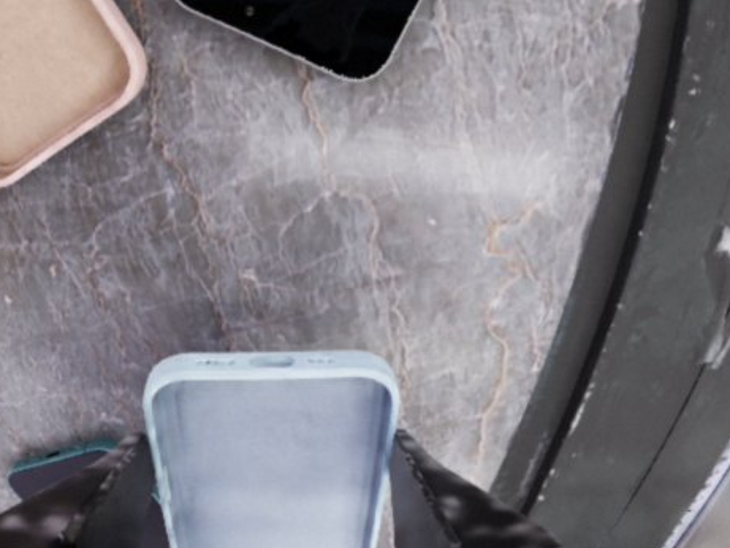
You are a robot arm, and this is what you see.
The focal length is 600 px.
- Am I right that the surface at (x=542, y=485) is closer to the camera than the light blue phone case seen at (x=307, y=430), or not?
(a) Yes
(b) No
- b
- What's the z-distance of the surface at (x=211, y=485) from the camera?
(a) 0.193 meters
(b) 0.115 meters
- a
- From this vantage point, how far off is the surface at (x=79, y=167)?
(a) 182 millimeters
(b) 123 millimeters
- a
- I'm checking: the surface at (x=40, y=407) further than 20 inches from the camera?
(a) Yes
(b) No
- b
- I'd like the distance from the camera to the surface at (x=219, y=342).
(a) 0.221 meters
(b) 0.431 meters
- a
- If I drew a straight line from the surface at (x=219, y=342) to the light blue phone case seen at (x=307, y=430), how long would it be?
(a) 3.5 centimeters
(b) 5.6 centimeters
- b
